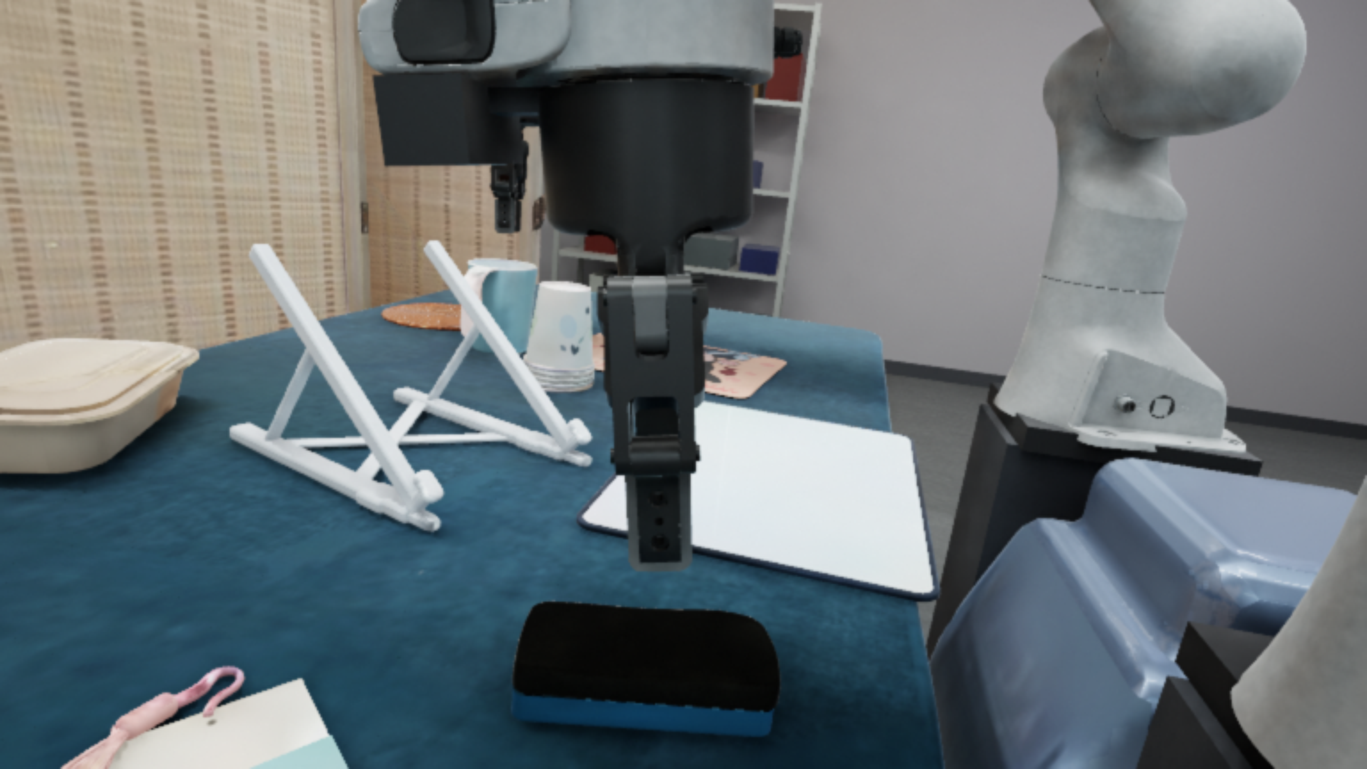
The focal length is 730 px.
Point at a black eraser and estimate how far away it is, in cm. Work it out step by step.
Position in the image: (570, 652)
Opposite edges: (514, 658), (779, 676)
Size in pixels = √((779 - 514)² + (676 - 658)²) = 266 px
Actual size ≈ 10.8 cm
Depth = focal length × actual size / size in pixels = 730 × 10.8 / 266 = 29.6 cm
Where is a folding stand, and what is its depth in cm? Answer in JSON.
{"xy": [410, 509], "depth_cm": 43.4}
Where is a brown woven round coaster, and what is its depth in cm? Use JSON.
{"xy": [433, 312], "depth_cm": 98.5}
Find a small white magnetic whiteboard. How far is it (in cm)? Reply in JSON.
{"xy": [759, 508], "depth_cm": 50.1}
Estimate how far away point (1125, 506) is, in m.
0.56
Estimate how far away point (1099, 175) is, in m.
0.69
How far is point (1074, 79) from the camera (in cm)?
70.3
